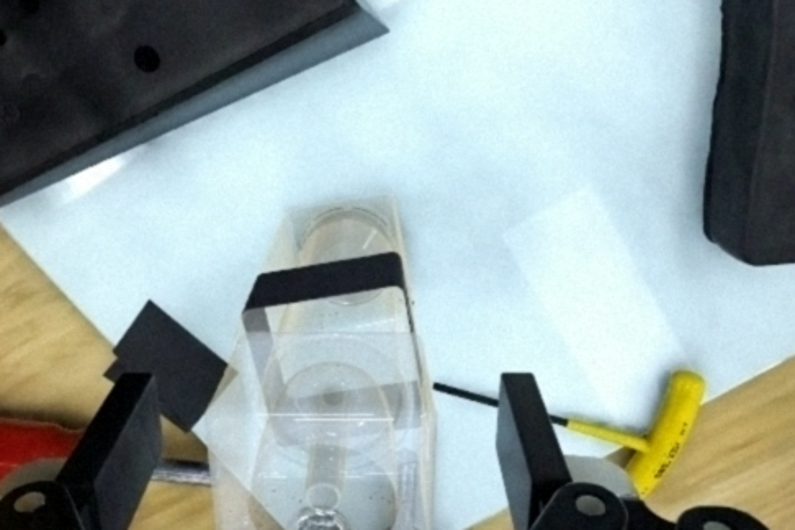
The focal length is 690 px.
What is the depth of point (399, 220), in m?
0.28
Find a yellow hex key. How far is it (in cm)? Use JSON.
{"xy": [656, 463], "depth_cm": 30.5}
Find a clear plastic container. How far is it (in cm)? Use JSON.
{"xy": [326, 318], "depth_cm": 17.5}
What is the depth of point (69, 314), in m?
0.30
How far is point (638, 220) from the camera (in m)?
0.28
